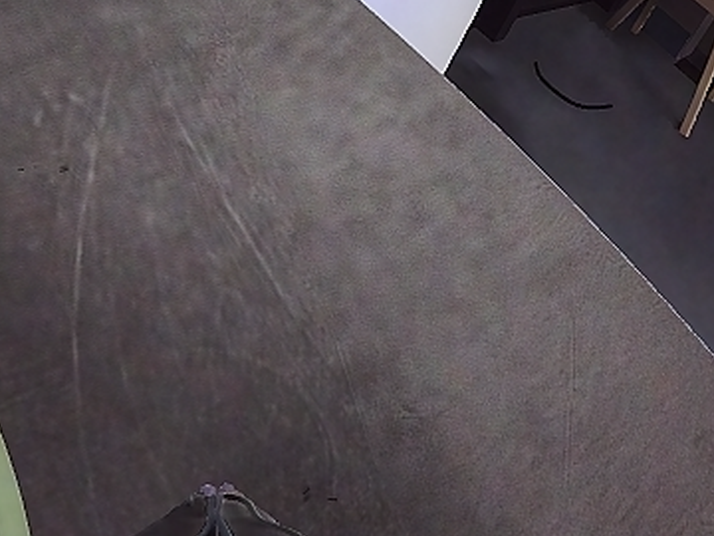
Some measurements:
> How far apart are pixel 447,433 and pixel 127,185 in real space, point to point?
Best guess: 23.6 cm.
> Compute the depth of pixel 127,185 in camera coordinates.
45.8 cm or so.
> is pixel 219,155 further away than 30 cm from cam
yep
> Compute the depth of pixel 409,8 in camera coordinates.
I'd estimate 116.4 cm.
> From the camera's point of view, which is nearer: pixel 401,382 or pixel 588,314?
Pixel 401,382 is in front.
